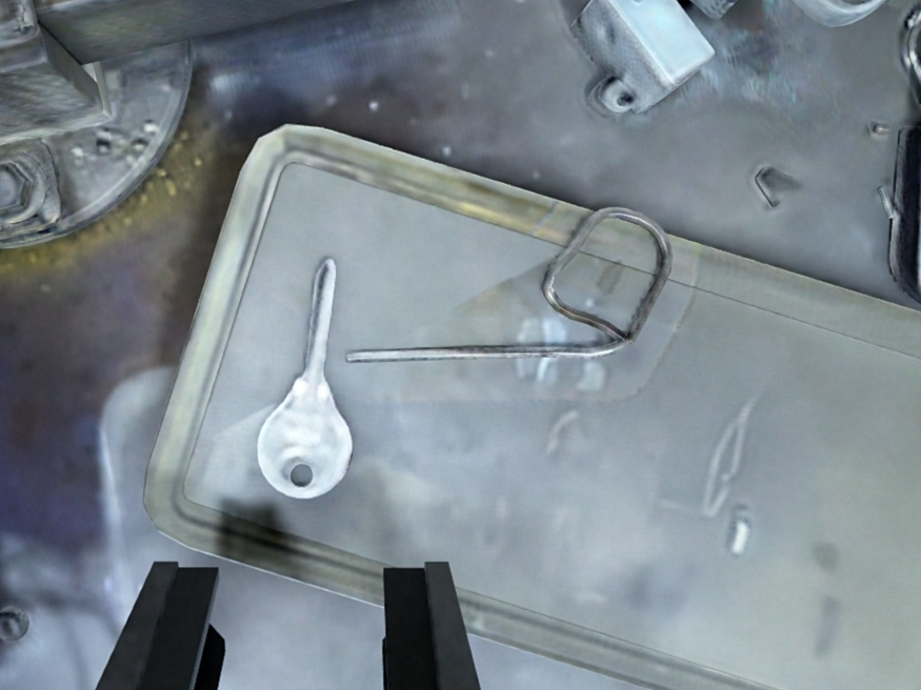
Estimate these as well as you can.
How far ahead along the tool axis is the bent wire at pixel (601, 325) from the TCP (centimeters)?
5.0 centimeters along the approach axis.
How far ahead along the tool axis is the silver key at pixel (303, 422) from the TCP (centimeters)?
4.0 centimeters along the approach axis.
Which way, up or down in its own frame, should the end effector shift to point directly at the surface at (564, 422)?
Move the gripper up.
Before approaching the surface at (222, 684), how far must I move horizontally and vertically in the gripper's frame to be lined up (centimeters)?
Shift 2.7 centimeters left and 6.7 centimeters down.
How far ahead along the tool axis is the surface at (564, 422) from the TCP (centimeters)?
4.4 centimeters along the approach axis.
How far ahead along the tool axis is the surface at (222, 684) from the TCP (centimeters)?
4.5 centimeters along the approach axis.
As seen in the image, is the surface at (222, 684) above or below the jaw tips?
The surface at (222, 684) appears below the jaw tips in the image.
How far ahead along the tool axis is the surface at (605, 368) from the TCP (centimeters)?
4.9 centimeters along the approach axis.
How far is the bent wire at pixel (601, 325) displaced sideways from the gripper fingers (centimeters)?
Roughly 6.5 centimeters right.
